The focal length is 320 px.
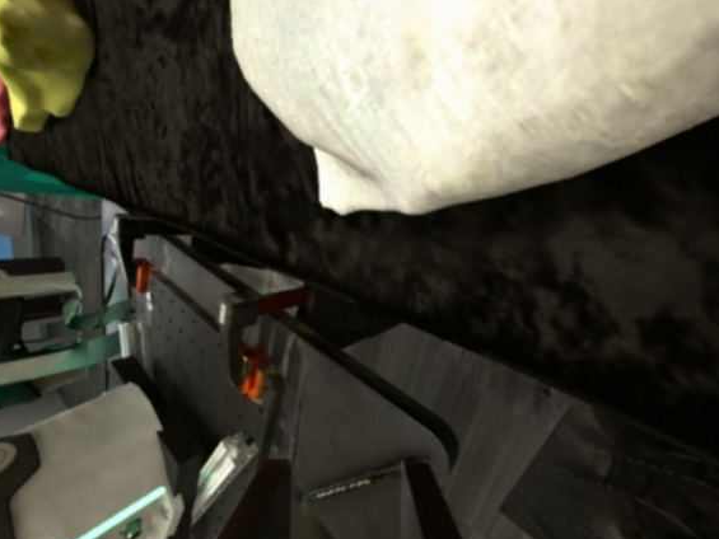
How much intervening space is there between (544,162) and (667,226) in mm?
38

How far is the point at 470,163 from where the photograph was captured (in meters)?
0.067

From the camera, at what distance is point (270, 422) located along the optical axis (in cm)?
28.4

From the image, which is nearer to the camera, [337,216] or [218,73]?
[337,216]

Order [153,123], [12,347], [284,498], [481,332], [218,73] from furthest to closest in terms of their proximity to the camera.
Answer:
1. [12,347]
2. [153,123]
3. [218,73]
4. [481,332]
5. [284,498]

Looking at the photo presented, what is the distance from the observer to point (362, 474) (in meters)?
0.225

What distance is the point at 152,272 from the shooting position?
1.305 ft

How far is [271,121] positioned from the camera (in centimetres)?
14.4

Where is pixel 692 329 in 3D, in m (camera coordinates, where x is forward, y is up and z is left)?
(0.071, -0.014, -0.075)

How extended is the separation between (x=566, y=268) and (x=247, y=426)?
12.21 inches

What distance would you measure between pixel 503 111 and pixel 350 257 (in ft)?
0.254

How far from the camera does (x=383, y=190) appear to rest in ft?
0.302

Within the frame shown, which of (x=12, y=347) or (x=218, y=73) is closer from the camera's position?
(x=218, y=73)

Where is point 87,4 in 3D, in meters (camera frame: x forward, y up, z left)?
(0.262, 0.211, 0.218)

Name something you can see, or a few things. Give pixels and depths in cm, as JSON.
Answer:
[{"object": "bright yellow cloth", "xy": [24, 41], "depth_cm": 22.8}]

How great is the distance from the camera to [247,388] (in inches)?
10.99

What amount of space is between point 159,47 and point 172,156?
0.066m

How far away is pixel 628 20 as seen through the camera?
47mm
